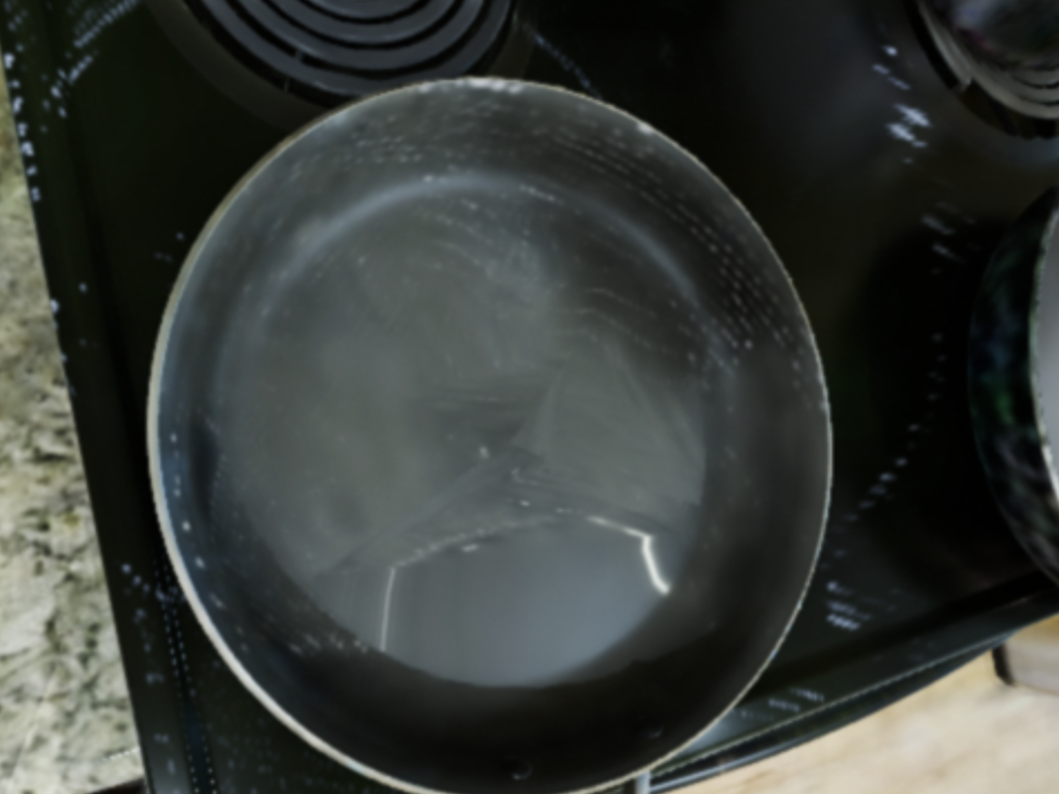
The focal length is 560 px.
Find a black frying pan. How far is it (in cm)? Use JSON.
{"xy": [579, 383], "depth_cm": 26.3}
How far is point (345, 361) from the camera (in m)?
0.234
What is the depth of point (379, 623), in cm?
23.3
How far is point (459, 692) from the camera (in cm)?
23.9
